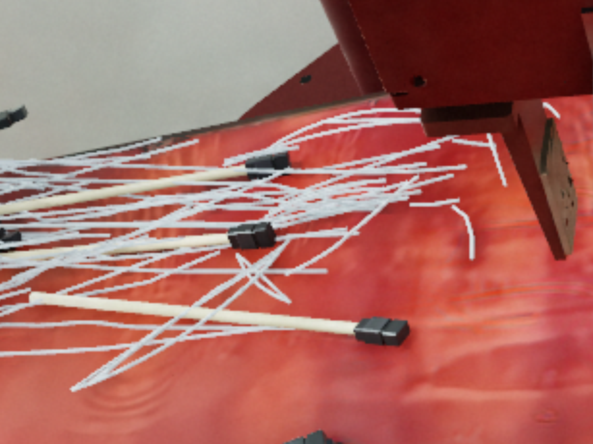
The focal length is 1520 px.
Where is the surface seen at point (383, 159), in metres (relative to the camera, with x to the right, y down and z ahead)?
(0.041, -0.029, 0.707)

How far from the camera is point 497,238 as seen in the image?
638 millimetres

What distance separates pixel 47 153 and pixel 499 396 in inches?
50.44

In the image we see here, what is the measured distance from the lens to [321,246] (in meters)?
0.678

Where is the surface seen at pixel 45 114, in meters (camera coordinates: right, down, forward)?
(-0.286, -0.123, 1.750)

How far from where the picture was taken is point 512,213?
64.6cm

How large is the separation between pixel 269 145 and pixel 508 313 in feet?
0.624

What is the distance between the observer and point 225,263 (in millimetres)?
695

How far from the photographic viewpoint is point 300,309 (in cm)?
65.3

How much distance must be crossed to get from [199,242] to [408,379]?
147 millimetres

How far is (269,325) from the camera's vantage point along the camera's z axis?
0.649 m

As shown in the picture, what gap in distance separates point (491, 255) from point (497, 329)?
1.67 inches

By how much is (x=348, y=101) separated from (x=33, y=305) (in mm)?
181

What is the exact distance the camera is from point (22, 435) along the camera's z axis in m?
0.663

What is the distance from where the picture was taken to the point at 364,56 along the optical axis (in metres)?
1.155

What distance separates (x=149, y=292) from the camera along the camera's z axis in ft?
2.300

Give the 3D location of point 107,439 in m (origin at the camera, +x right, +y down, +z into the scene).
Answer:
(-0.078, 0.090, 0.641)
